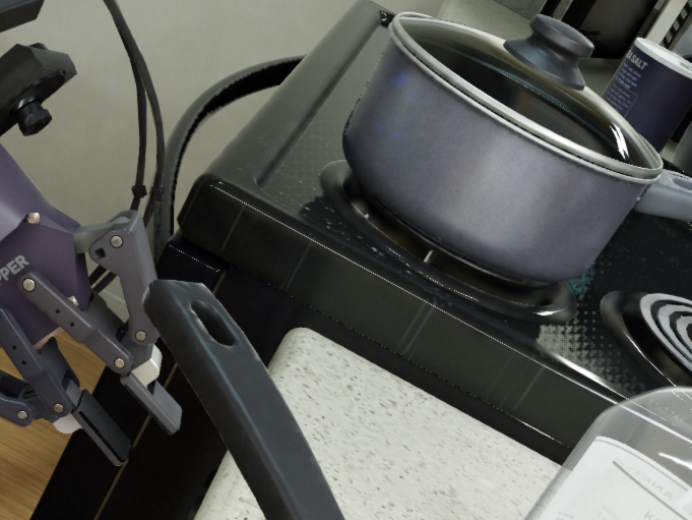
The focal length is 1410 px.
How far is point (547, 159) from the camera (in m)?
0.81
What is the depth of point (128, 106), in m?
2.46
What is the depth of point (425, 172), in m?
0.84
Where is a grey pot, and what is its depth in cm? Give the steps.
Location: (467, 182)
Edges: (356, 101), (611, 236)
Apparent size = √((611 − 356)² + (236 − 101)²) = 289 px
Real size ≈ 17.7 cm
Depth = focal length × real size ÷ apparent size = 1410 × 17.7 ÷ 289 = 86.4 cm
